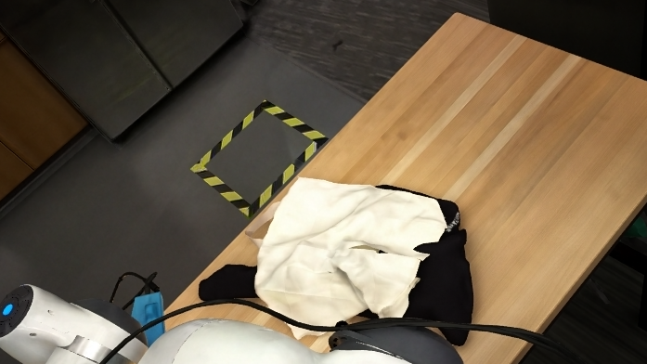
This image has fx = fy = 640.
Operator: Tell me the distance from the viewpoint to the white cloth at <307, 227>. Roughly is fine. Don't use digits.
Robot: One hundred twenty-four centimetres.
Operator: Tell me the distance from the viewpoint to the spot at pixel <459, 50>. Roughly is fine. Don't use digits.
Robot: One hundred forty-four centimetres.
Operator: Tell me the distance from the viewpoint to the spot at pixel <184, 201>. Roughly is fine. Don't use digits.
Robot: Two hundred eighty-nine centimetres.
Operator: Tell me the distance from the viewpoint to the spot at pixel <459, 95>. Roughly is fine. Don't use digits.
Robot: One hundred thirty-seven centimetres.
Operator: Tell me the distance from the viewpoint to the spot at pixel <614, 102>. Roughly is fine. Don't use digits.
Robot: One hundred twenty-three centimetres.
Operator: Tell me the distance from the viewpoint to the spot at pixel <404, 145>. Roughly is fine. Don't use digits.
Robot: One hundred thirty-four centimetres.
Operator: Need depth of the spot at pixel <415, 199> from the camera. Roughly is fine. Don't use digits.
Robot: One hundred eighteen centimetres.
